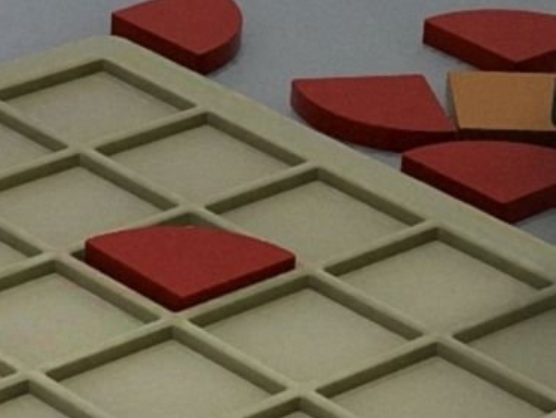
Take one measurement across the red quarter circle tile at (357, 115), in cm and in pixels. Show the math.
Physical size: about 2.6 cm
Edges: (301, 117), (445, 112)
Apparent size = sqrt((445 - 301)^2 + (117 - 112)^2) = 144 px
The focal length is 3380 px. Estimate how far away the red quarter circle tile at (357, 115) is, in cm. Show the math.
Distance from the camera = focal length * physical size / apparent size = 3380 * 2.6 / 144 = 61.0 cm
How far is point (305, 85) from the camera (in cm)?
60.3
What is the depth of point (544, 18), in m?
0.633
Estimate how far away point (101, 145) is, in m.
0.579
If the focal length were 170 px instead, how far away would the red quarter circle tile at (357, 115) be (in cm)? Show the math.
Distance from the camera = focal length * physical size / apparent size = 170 * 2.6 / 144 = 3.1 cm
